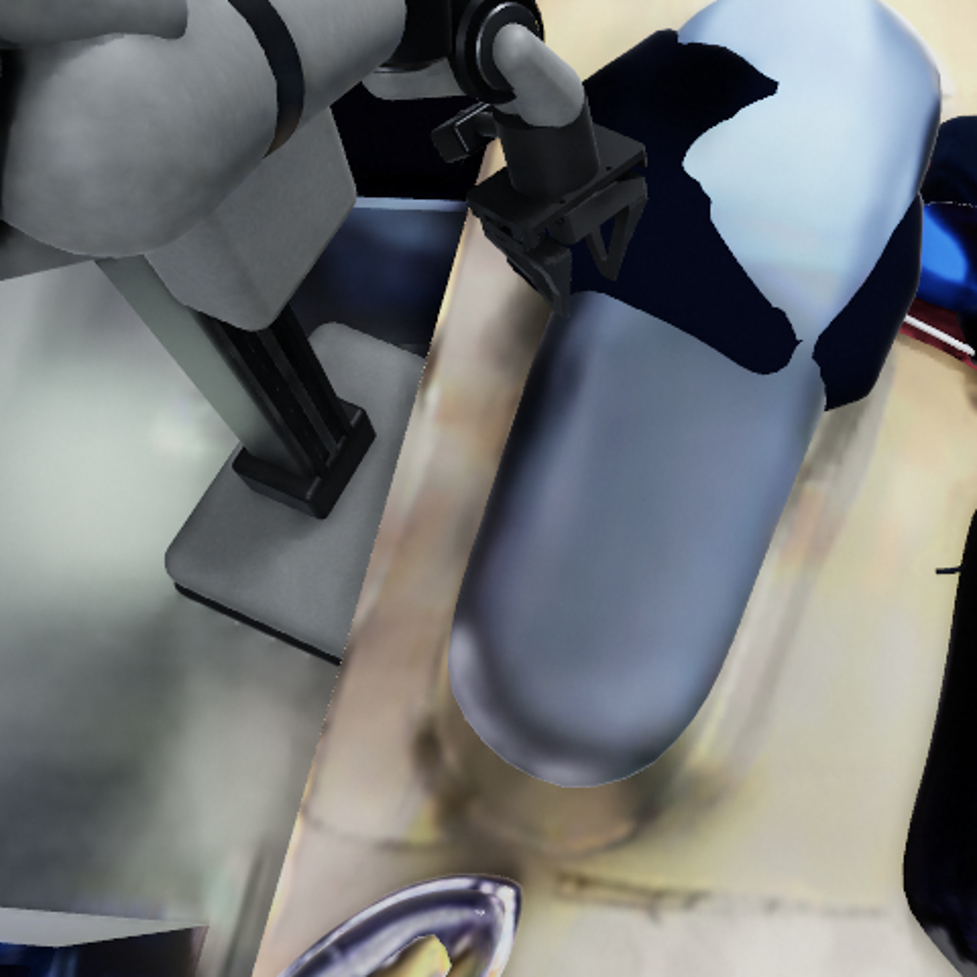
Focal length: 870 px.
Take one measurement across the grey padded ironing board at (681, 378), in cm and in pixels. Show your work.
Real size ≈ 22.6 cm
Endpoints: (547, 323), (813, 433)
Size in the image = √((813 - 547)² + (433 - 323)²) = 288 px
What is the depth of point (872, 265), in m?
0.74
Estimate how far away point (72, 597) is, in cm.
140.7
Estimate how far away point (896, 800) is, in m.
0.67
